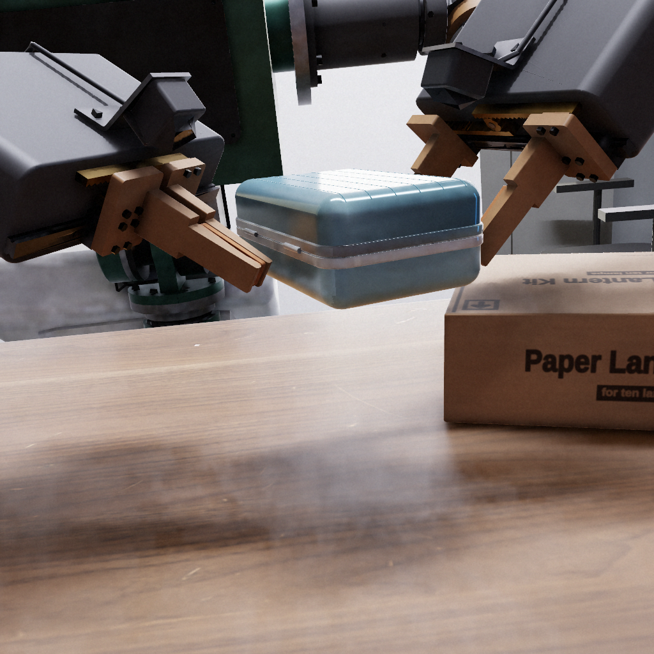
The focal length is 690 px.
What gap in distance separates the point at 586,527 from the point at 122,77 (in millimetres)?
315

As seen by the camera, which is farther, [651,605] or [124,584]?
[124,584]

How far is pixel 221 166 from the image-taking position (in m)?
0.77

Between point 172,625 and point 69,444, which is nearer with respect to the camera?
point 172,625

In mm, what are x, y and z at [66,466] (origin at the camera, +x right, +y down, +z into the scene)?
(-147, 79, 390)

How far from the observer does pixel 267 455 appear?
38.1 cm

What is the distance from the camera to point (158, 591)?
280 mm

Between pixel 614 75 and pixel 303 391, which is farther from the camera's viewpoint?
pixel 303 391

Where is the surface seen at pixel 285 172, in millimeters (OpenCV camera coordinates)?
(-83, -305, 1369)

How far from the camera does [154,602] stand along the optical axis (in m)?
0.27

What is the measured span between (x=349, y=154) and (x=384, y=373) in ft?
3.15

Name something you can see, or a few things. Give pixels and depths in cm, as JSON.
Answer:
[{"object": "blue case", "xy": [329, 215], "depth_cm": 25.8}]

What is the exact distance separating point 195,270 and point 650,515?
0.67 metres

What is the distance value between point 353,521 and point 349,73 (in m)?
1.15

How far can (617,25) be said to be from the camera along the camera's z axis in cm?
28.6

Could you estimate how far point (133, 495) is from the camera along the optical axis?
13.89 inches

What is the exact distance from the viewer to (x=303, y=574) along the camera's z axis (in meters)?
0.28

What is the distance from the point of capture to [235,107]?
731 mm
